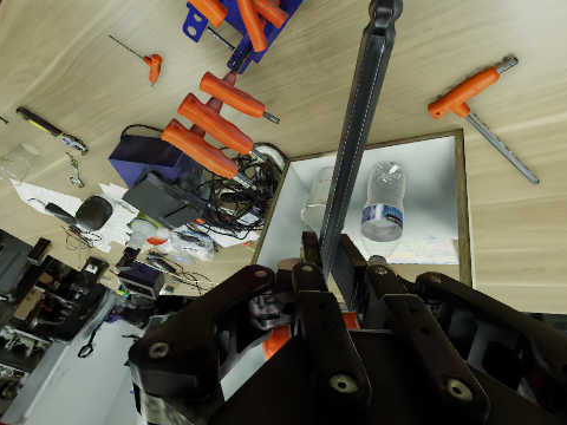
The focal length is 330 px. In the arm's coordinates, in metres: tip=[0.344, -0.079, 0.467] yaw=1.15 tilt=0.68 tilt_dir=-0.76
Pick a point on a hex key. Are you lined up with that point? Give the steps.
Hex key: pixel (245, 104)
Where the gripper would land if lowered vertically: above the picture
Offset right in the picture ~ -0.107 m
Offset up in the picture ~ -0.072 m
Picture right, in the arm's axes = (cos(yaw), sin(yaw)) = (cos(1.15), sin(1.15)) = (0.408, 0.913)
Picture up, in the arm's axes = (-sin(yaw), cos(yaw)) = (-0.913, 0.408)
Move = offset right * picture right + offset up * picture up = -0.107 * (0.408, 0.913) + (-0.072) * (-0.913, 0.408) = (0.022, -0.127) m
Goal = tip + move = (0.344, -0.079) + (0.022, -0.127) = (0.366, -0.206) m
Length of the move = sqrt(0.022**2 + (-0.127)**2) = 0.129 m
Lined up (within 0.02 m)? 0.129 >= 0.02, so no
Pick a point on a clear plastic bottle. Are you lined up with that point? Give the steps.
Clear plastic bottle: pixel (385, 193)
Where the gripper would land if lowered vertically: above the picture
Offset right in the picture ~ 0.098 m
Offset up in the picture ~ -0.279 m
Picture right, in the arm's axes = (cos(yaw), sin(yaw)) = (cos(1.15), sin(1.15)) = (0.408, 0.913)
Picture up, in the arm's axes = (-sin(yaw), cos(yaw)) = (-0.913, 0.408)
Move = offset right * picture right + offset up * picture up = 0.098 * (0.408, 0.913) + (-0.279) * (-0.913, 0.408) = (0.295, -0.024) m
Goal = tip + move = (0.344, -0.079) + (0.295, -0.024) = (0.639, -0.103) m
Length of the move = sqrt(0.295**2 + (-0.024)**2) = 0.296 m
Lined up (within 0.02 m)? 0.296 >= 0.02, so no
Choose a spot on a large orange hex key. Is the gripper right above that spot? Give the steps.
Large orange hex key: pixel (440, 108)
Where the gripper would land if lowered vertically: above the picture
Offset right in the picture ~ 0.128 m
Offset up in the picture ~ -0.153 m
Picture right, in the arm's axes = (cos(yaw), sin(yaw)) = (cos(1.15), sin(1.15)) = (0.408, 0.913)
Picture up, in the arm's axes = (-sin(yaw), cos(yaw)) = (-0.913, 0.408)
Move = offset right * picture right + offset up * picture up = 0.128 * (0.408, 0.913) + (-0.153) * (-0.913, 0.408) = (0.192, 0.054) m
Goal = tip + move = (0.344, -0.079) + (0.192, 0.054) = (0.536, -0.025) m
Length of the move = sqrt(0.192**2 + 0.054**2) = 0.199 m
Lined up (within 0.02 m)? 0.199 >= 0.02, so no
